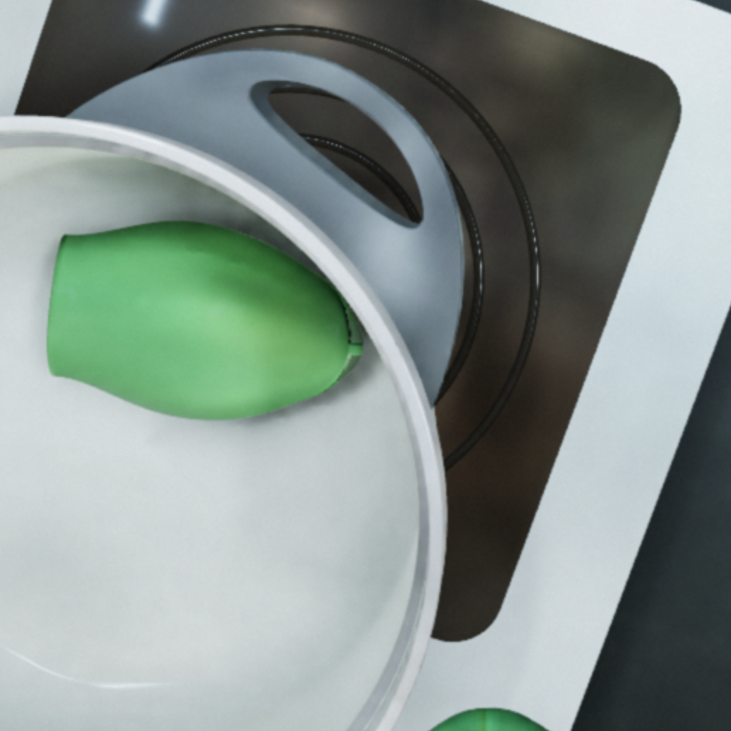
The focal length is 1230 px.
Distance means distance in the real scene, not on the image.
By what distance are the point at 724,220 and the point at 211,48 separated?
0.097 meters

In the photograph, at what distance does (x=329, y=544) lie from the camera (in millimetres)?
230

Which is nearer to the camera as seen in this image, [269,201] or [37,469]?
[269,201]

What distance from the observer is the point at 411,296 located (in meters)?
0.174

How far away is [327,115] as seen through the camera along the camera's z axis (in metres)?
0.220

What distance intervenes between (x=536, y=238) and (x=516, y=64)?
32mm

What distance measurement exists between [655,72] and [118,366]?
0.353 feet

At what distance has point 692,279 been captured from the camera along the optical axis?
0.715 feet

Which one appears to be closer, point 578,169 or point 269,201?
point 269,201

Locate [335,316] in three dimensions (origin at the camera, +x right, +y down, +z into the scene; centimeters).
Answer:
(-0.5, -0.9, 21.3)

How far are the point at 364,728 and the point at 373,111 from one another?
8.8 cm

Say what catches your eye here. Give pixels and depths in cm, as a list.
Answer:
- green husk leaf (183, 308): 21.2 cm

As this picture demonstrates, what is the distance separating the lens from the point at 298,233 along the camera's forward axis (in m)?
0.166

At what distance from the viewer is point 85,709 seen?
23.6 centimetres

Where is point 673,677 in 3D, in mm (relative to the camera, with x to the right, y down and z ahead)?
(66, 66, 264)

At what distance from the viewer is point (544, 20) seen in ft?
0.701

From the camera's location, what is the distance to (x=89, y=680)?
0.781 ft
